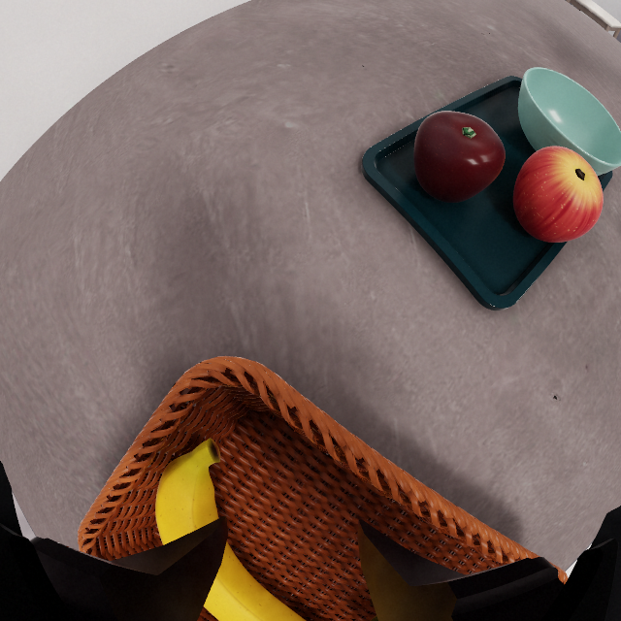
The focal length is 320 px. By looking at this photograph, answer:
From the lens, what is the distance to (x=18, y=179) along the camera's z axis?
0.281m

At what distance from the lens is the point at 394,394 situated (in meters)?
0.197

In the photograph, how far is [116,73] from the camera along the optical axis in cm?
30.4

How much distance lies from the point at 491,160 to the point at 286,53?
0.267 meters

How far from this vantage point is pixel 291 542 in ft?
0.574

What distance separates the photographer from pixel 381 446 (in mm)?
191

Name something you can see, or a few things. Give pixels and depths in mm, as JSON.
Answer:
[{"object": "dark purple fruit", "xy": [471, 154], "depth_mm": 157}, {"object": "red yellow fruit", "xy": [550, 198], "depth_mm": 155}]

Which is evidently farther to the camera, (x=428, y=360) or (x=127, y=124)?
(x=127, y=124)

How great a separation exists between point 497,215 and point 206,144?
0.257m

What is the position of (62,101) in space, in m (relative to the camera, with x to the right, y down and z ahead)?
(-0.365, -0.308, 0.293)

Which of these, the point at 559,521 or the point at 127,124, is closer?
the point at 559,521

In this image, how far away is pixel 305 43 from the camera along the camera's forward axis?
27.9 cm

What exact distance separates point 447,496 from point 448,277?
15.4 centimetres

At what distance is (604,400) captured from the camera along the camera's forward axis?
17.9 cm

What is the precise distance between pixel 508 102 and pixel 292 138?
23.8cm

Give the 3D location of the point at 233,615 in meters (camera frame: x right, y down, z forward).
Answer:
(-0.048, 0.190, 0.129)

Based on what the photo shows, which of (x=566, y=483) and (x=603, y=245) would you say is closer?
(x=566, y=483)

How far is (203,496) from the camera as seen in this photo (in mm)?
150
